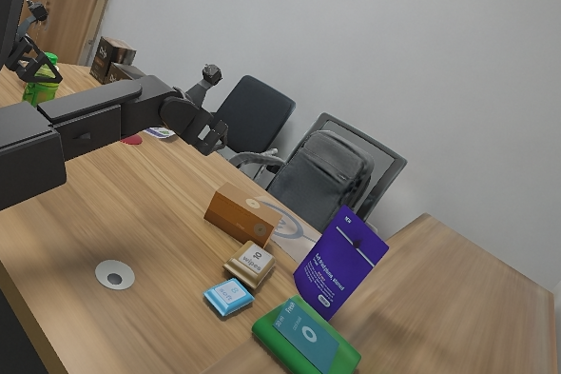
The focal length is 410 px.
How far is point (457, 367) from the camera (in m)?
0.824
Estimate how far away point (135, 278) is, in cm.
68.3
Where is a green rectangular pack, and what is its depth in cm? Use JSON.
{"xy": [343, 355], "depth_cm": 67.7}
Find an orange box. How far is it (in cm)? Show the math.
Location: (236, 214)
Opposite edges: (212, 198), (271, 235)
Span in pixels = √((271 - 212)² + (235 - 198)²) = 70 px
Physical span ≈ 15.3 cm
Distance from the camera = focal length × physical span / span in pixels = 410 × 15.3 / 70 = 89.6 cm
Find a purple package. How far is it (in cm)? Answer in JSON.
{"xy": [346, 251], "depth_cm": 78.9}
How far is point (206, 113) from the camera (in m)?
0.712
